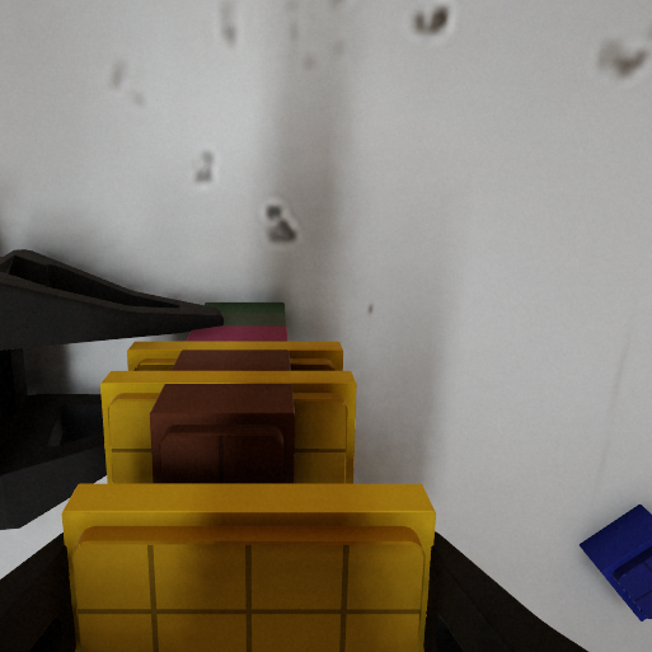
Operator: From where the camera is, is the blue square brick seen at x=638, y=553 the more distant one compared to the yellow flat brick seen at x=160, y=566?
Robot: yes
Operator: Give an estimate of the distance between the yellow flat brick seen at x=160, y=566 and the blue square brick seen at x=638, y=553. Use metres. Tell me briefly.
Robot: Roughly 0.23 metres.
Operator: Which one is closer up, the spot at pixel x=465, y=348 or the brown square brick seen at x=191, y=357? Tell me briefly.
Robot: Closer: the brown square brick seen at x=191, y=357
Operator: How distant is the brown square brick seen at x=191, y=357 from the spot at pixel x=465, y=348 (metres)? Answer in a sentence.
Robot: It comes to 0.13 metres.
